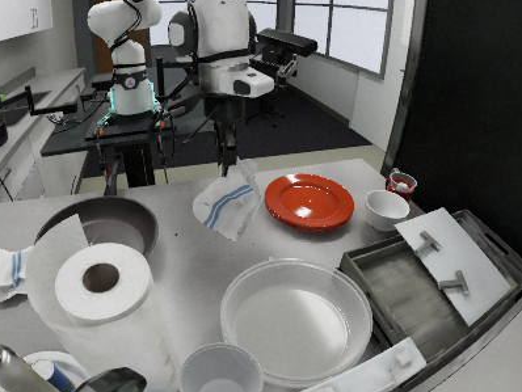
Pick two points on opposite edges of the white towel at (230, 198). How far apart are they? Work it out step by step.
Real span ≈ 17.2 cm
Opposite edges: (211, 229), (254, 161)
Apparent span = √((254 - 211)² + (229 - 161)²) = 80 px
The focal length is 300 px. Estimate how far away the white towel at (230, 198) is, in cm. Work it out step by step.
Depth = focal length × real span / apparent span = 300 × 17.2 / 80 = 64.5 cm
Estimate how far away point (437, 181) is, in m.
0.807
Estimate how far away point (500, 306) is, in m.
0.388
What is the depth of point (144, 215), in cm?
73.0
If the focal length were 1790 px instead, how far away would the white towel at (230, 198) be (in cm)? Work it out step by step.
Depth = focal length × real span / apparent span = 1790 × 17.2 / 80 = 384.9 cm
